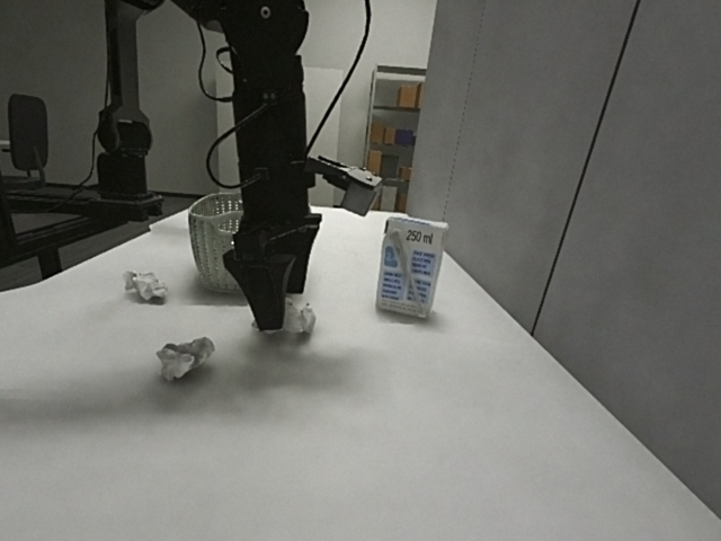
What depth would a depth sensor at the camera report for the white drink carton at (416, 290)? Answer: Approximately 430 millimeters.
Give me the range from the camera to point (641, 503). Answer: Approximately 226 millimeters.
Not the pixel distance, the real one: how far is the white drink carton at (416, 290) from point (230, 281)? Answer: Approximately 220 millimeters.
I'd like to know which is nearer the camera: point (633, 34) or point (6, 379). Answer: Point (6, 379).
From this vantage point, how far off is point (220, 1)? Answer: Approximately 249 millimeters.
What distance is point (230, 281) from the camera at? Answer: Approximately 437 millimeters.
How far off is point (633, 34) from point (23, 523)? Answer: Approximately 522 millimeters.
